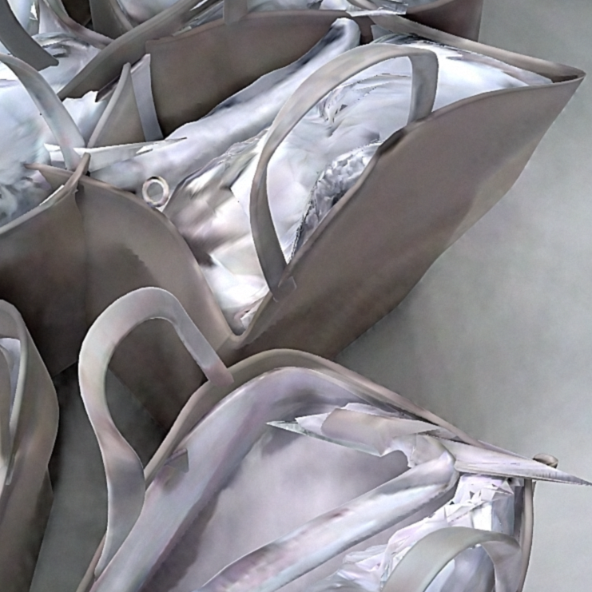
Query: Distance, the surface at <151, 47> to the stuffed beige tote @ <264, 256>? Report lengths in centimetres. No need to be exact. Just the number.
Result: 18
Query: Please report the distance between the lens and the stuffed beige tote @ <264, 256>. Report lengths in centimetres. No need to be exact. Just the number.
Result: 82
Query: Tell me the distance from the viewpoint to the surface at <151, 47>. Report lengths in centimetres. No need to be exact. Just the number.
Result: 91
Query: For the surface at <336, 272> and the surface at <575, 500>, which is farther from the camera?
Result: surface at <575, 500>
Query: I want to know how far the surface at <504, 155> is from the camera. Report lengths in centimetres. No need to be exact. Just the number.
Result: 98
Query: What is the distance between the surface at <504, 155> and the surface at <336, 272>, measured point to point? Report lengths in centimetres. No need to be exact. Just the number.
Result: 15
Query: Is the camera closer to the surface at <152, 123> than to the surface at <527, 264>?
Result: Yes.
Query: Compute the norm of the vector from the surface at <152, 123> to the surface at <527, 264>. Report lengths in centimetres. No need to be exact. Just the number.
Result: 39
